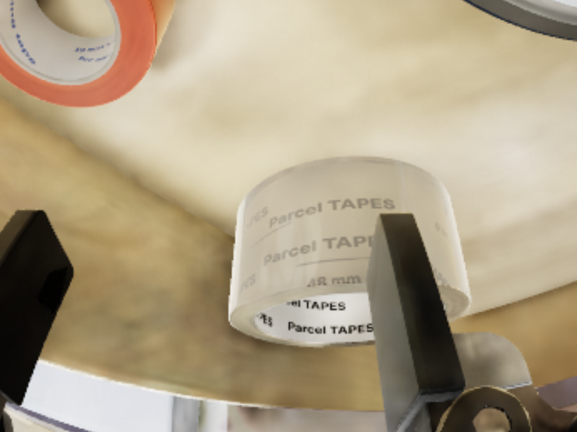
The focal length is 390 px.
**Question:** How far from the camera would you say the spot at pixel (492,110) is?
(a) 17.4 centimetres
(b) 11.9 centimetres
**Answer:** (b)

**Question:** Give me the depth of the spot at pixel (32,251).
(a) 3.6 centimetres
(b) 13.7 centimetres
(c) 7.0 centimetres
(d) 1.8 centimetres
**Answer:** (c)

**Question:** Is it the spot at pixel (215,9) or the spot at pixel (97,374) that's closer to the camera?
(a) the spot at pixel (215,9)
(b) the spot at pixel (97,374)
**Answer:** (a)

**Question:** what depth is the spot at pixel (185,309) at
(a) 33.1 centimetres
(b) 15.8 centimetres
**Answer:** (b)

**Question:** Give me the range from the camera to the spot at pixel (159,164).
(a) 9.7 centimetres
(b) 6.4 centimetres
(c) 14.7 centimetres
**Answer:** (c)

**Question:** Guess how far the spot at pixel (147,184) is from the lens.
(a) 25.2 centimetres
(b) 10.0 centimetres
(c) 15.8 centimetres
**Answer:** (c)

